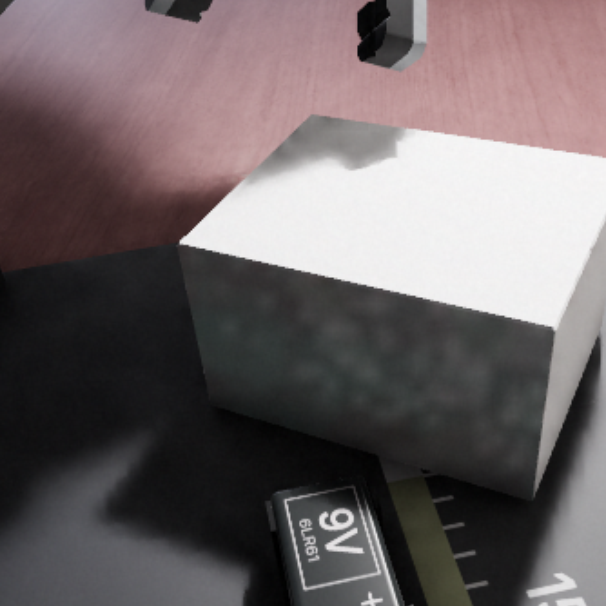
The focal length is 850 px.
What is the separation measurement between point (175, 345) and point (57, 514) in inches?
3.12

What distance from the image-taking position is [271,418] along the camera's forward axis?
0.877ft

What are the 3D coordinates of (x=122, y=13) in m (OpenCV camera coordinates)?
(-0.118, -0.188, 0.592)

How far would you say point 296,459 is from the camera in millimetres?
256

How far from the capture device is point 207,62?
51.4 centimetres

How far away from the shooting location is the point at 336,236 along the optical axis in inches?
9.36

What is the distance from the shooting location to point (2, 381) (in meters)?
0.298

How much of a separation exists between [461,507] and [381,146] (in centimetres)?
11.7

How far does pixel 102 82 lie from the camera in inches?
19.86

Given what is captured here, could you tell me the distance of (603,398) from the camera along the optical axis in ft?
0.868

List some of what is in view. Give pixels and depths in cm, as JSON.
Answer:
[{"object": "white box", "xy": [405, 294], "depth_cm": 21.4}]

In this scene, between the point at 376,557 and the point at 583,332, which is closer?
the point at 376,557

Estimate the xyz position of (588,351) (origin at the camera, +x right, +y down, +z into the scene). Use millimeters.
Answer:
(93, 16, 274)

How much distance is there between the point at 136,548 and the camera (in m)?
0.234

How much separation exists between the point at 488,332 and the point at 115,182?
25.0 cm
